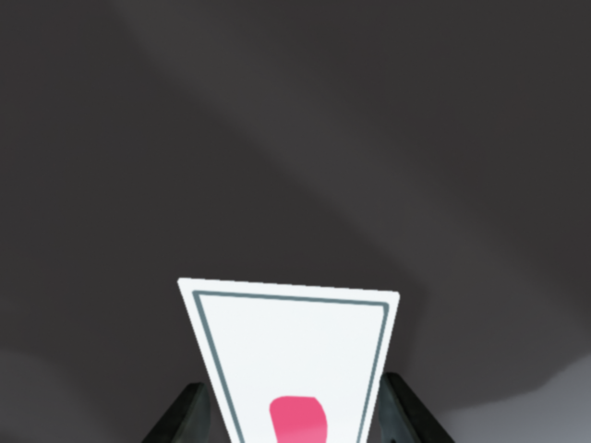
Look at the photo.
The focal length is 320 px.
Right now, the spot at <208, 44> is 3.6 inches from the gripper tips.
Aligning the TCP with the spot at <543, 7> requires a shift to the right.
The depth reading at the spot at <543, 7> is 2.4 inches.
